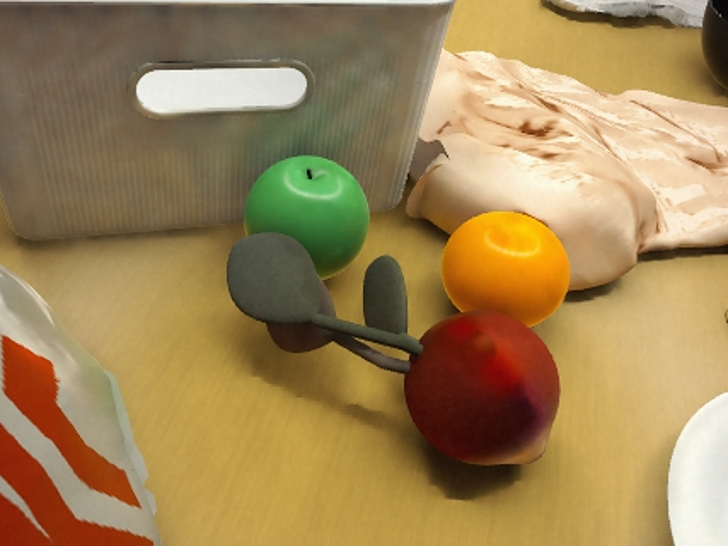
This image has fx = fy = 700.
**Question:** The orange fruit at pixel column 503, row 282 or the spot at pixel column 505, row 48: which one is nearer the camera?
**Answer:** The orange fruit at pixel column 503, row 282

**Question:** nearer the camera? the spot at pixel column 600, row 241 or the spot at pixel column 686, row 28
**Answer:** The spot at pixel column 600, row 241

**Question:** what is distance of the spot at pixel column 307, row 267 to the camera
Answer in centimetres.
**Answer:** 36.5cm

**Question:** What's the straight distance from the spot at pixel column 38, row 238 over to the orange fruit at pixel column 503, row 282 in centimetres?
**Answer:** 29.2cm

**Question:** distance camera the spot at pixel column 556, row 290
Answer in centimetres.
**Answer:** 40.8cm

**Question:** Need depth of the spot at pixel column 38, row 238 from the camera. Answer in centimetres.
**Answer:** 44.2cm

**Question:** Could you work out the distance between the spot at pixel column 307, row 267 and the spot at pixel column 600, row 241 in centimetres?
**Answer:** 20.2cm

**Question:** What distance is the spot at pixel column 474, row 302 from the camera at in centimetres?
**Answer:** 40.9cm

